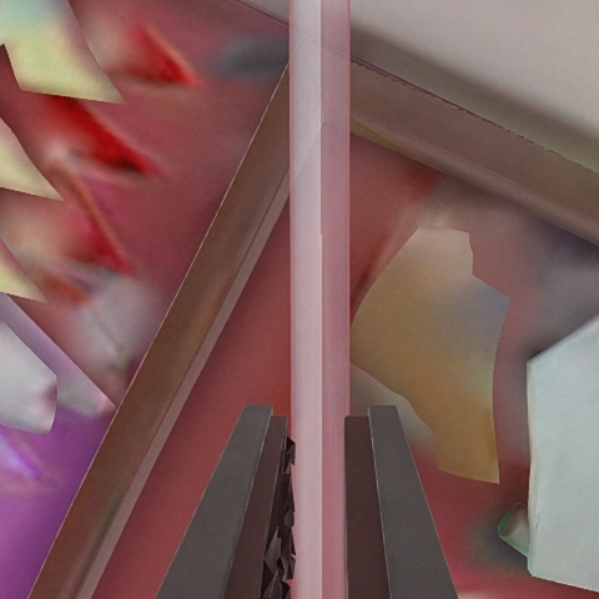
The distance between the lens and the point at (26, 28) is 14.2 cm.
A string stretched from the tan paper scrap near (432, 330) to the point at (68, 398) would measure 10.2 cm.
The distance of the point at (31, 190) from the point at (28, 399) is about 5.5 cm.
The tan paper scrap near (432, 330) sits 14.4 cm from the camera.
